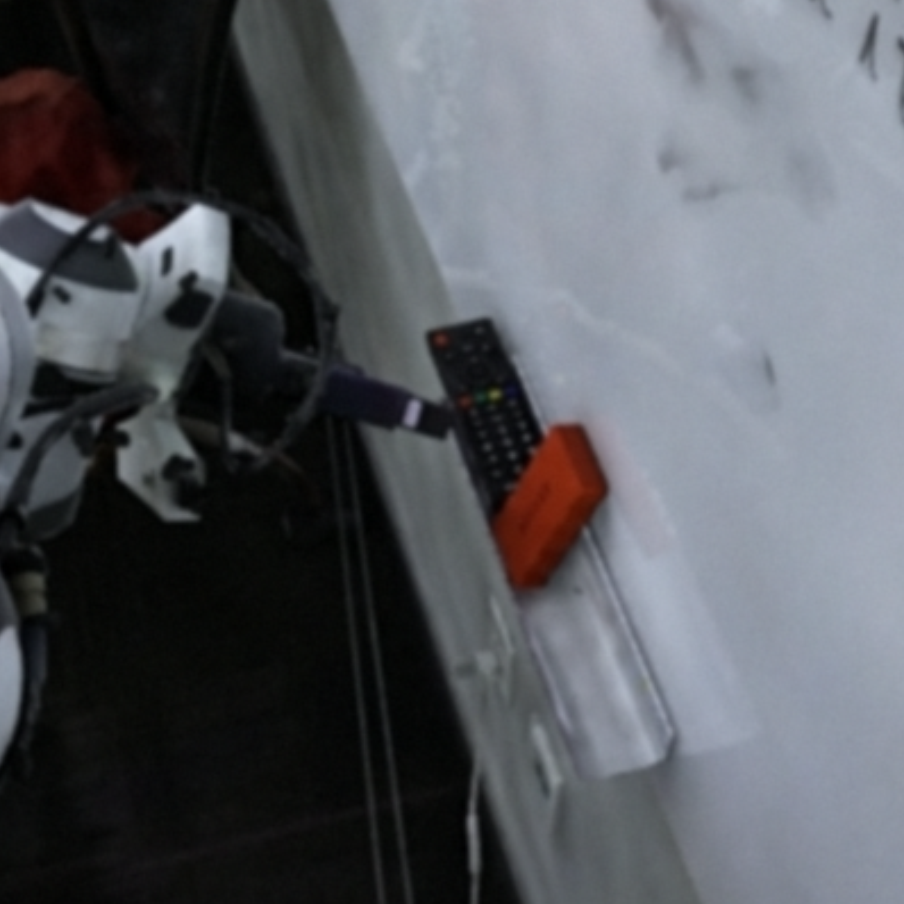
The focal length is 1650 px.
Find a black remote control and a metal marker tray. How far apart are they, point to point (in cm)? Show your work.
Black remote control: pixel (509, 428), depth ~ 113.4 cm
Metal marker tray: pixel (621, 716), depth ~ 103.6 cm
Difference in the image plane ~ 19.4 cm
Depth difference = 113.4 - 103.6 = 9.8 cm
Distance = sqrt(difference in the image plane**2 + depth difference**2) = sqrt(19.4**2 + 9.8**2) = 21.7 cm
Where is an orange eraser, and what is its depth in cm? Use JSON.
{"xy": [562, 514], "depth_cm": 102.2}
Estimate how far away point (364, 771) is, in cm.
204.2
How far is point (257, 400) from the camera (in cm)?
100.9
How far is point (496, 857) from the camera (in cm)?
195.9
